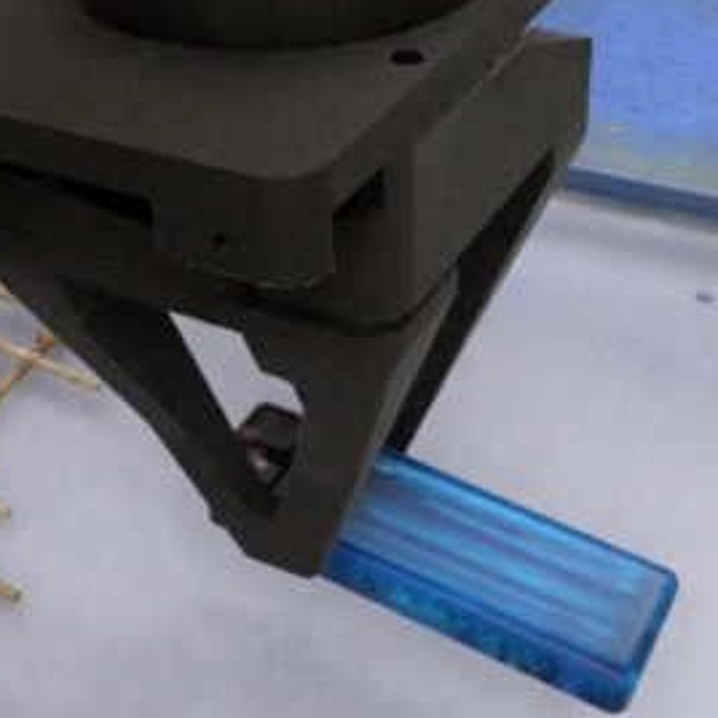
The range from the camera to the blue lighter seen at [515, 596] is 8.3 in.
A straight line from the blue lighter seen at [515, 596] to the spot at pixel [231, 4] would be 4.3 in long.
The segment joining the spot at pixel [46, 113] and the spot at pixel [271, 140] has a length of 1.0 in.
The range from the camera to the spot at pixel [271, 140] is 5.2 in.
